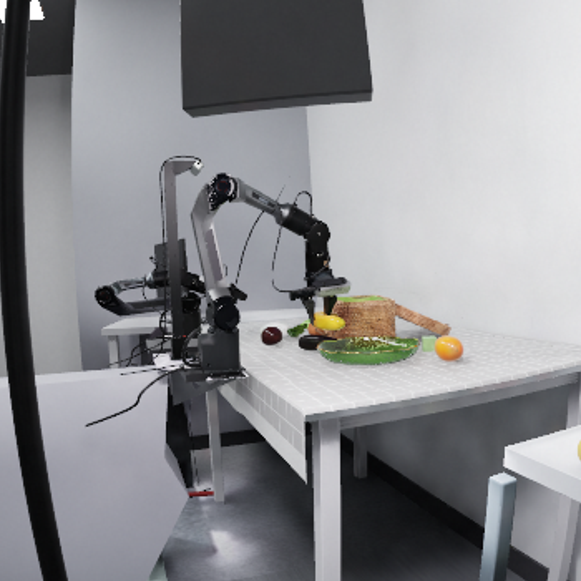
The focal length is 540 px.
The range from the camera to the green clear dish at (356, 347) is 1.4 m.
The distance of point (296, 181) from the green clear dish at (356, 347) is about 1.8 m.
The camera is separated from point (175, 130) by 2.8 m.
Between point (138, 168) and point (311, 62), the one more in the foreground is point (311, 62).
